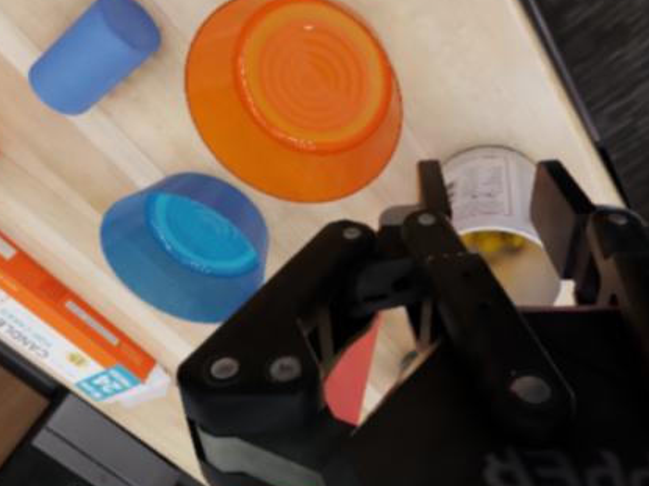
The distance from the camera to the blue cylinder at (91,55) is 0.296 meters.
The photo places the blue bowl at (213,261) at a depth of 0.427 meters.
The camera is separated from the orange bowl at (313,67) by 0.303 meters.
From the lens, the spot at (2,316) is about 0.498 meters away.
